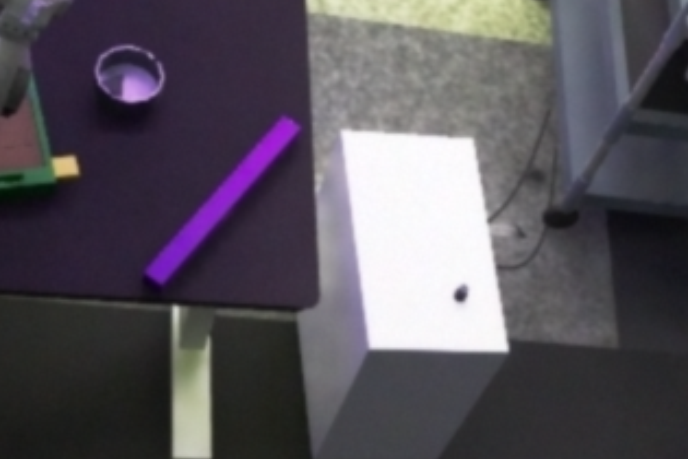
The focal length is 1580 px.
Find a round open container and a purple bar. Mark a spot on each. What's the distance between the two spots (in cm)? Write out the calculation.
Round open container: pixel (136, 95), depth ≈ 236.6 cm
Purple bar: pixel (210, 221), depth ≈ 228.0 cm
Difference across the image ≈ 23.4 cm
Depth difference = 236.6 - 228.0 = 8.6 cm
Total distance = √(difference across the image² + depth difference²) = √(23.4² + 8.6²) = 24.9 cm
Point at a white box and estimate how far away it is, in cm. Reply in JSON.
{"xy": [389, 392], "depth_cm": 274.0}
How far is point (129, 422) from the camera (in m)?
2.936
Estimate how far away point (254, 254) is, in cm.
231.5
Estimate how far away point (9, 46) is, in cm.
197.1
